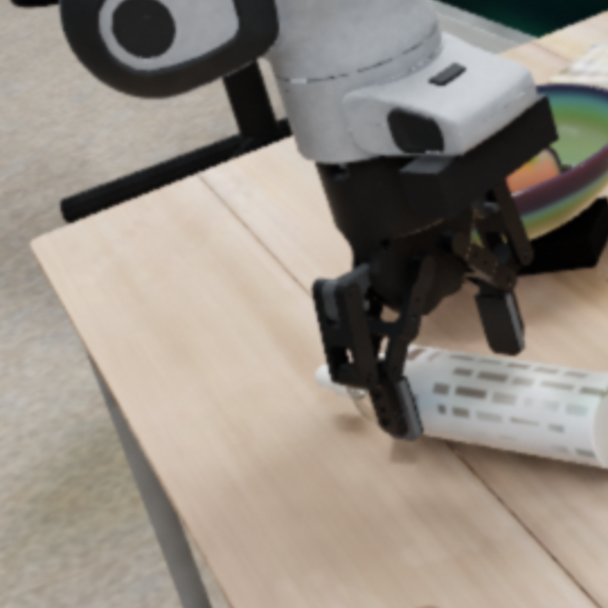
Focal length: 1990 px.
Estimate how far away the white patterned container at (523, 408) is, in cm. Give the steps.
Real size ≈ 4.8 cm
Edges: (518, 452), (530, 362)
Size in the image = √((530 - 518)² + (452 - 362)²) = 91 px
Distance from the camera = focal length · real size / size in the image = 1990 · 4.8 / 91 = 105.0 cm
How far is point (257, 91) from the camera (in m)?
2.682
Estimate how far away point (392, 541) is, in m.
1.038
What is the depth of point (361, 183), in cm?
101.2
